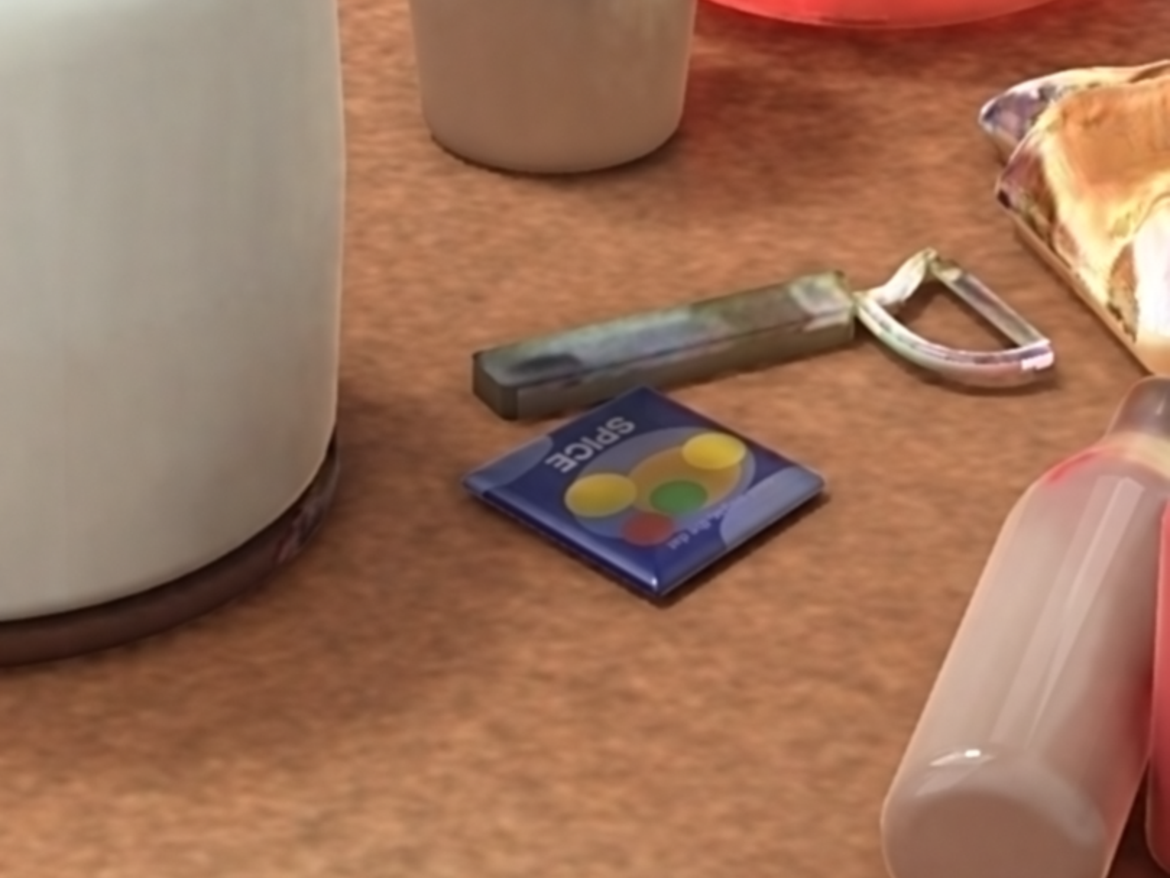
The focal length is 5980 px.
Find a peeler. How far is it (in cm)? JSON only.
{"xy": [661, 357], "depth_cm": 178.2}
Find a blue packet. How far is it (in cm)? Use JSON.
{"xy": [670, 463], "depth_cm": 172.6}
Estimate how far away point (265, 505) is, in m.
1.674
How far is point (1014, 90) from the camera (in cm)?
191.1
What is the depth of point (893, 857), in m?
1.505
